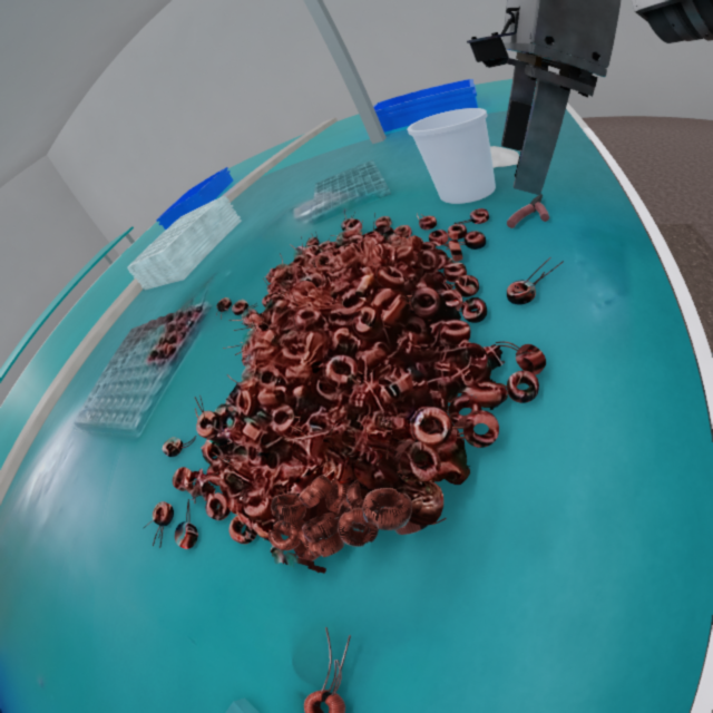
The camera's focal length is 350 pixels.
[INFO] dist the spot at column 350, row 363 to the small round component near column 185, row 533 (cm): 23.9
[INFO] distance from camera to the small round component near column 185, row 533 (cm): 29.2
[INFO] est. distance the coil near column 324, row 530 to the spot at column 423, row 477 (cm): 7.9
[INFO] farther target (the spot at column 342, row 181, the coil near column 324, row 530): spot at column 342, row 181
[INFO] depth reading for the spot at column 350, row 363 (cm): 27.8
[INFO] measured depth of the spot at column 374, row 357 (cm): 28.1
